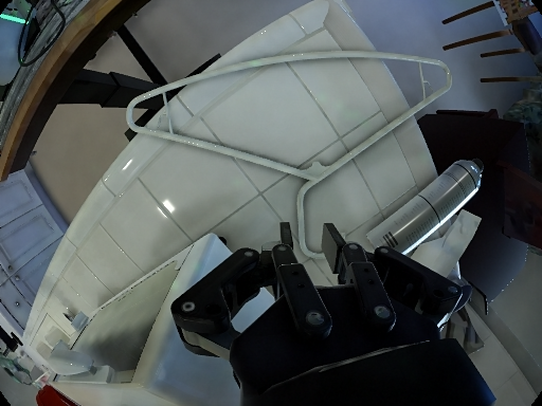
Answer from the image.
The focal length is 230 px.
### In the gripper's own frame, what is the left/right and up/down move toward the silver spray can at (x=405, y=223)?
Right 5.2 inches, then down 0.8 inches.

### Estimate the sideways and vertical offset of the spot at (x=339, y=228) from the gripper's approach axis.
Right 2.4 inches, then down 1.7 inches.

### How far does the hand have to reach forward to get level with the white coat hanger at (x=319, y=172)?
About 3.6 inches.

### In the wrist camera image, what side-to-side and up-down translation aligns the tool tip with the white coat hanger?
Right 1.1 inches, then up 1.2 inches.

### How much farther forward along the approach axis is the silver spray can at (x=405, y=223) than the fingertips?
About 2.2 inches.

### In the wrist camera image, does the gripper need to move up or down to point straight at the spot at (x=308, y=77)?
Up.

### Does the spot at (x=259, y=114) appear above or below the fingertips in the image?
Above.

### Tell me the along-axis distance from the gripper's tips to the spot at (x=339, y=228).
About 3.9 inches.

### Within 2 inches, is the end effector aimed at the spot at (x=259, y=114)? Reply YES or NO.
NO.

